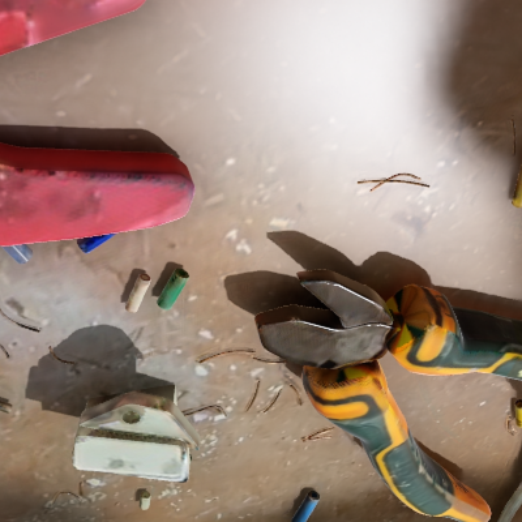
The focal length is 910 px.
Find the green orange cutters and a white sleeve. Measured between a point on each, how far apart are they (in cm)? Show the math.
Green orange cutters: pixel (413, 325), depth ≈ 26.9 cm
White sleeve: pixel (132, 300), depth ≈ 25.1 cm
Offset across the image ≈ 8.0 cm
Depth offset = 26.9 - 25.1 = 1.8 cm
Straight-line distance = √(offset across the image² + depth offset²) = √(8.0² + 1.8²) = 8.2 cm
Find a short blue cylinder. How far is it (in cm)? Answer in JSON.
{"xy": [309, 499], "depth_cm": 33.8}
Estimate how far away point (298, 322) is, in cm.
25.9
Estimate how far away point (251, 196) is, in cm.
24.4
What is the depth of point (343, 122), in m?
0.237
